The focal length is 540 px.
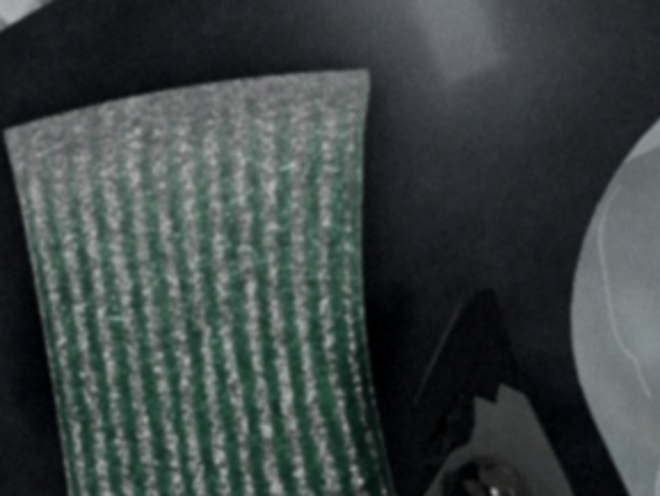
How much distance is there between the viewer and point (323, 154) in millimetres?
127

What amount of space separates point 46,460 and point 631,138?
0.575 ft

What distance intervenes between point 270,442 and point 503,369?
0.05 m

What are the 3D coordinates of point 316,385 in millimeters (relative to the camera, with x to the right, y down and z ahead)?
(-4, 32, 129)

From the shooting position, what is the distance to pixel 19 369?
13.3 cm

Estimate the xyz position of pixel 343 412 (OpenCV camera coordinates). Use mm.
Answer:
(2, 39, 130)

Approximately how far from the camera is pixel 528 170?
0.16 m

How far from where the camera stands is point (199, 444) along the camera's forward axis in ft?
0.40

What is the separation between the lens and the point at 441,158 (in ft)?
0.51

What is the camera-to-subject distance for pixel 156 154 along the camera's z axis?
12.3 cm

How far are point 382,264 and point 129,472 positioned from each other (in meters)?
0.08

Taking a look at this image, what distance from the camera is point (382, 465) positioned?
13.4cm

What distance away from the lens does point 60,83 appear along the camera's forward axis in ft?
0.45

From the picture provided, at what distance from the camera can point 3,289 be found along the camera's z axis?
13.3 cm

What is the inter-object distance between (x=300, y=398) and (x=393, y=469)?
0.133 ft

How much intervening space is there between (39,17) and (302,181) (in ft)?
0.28

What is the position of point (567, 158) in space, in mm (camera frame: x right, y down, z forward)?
(56, -22, 160)
